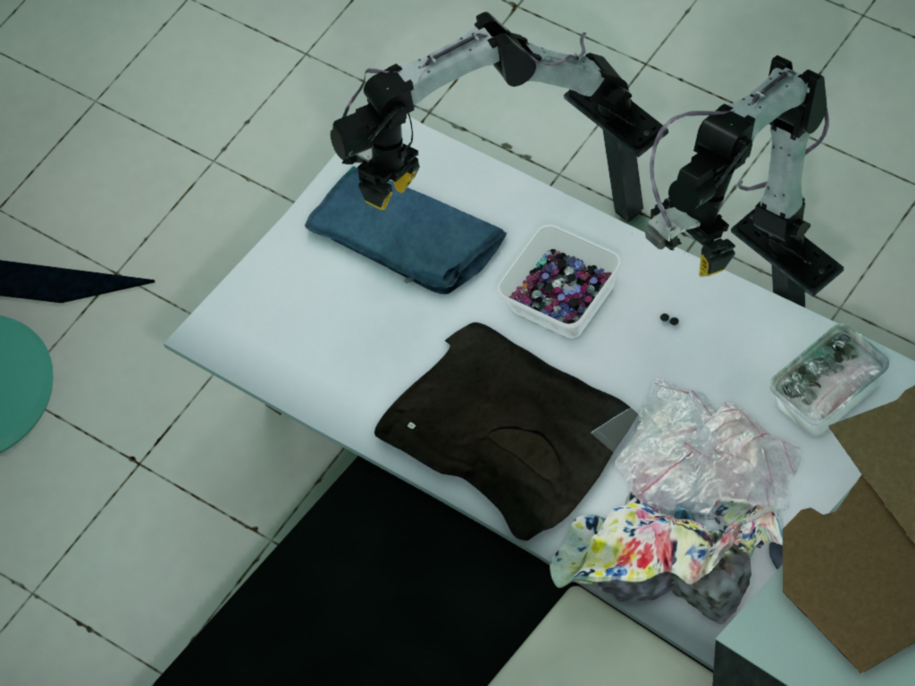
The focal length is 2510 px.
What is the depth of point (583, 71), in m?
4.638
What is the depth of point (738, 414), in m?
4.424
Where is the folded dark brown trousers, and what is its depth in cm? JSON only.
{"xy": [499, 431], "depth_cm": 444.8}
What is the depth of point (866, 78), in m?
5.199
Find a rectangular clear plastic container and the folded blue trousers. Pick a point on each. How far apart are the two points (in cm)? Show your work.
Rectangular clear plastic container: at (817, 429), depth ≈ 435.2 cm
Folded blue trousers: at (455, 254), depth ≈ 466.0 cm
Difference in the image plane ≈ 70.2 cm
Depth difference = 466.0 − 435.2 = 30.8 cm
Straight-line distance = √(difference in the image plane² + depth difference²) = √(70.2² + 30.8²) = 76.7 cm
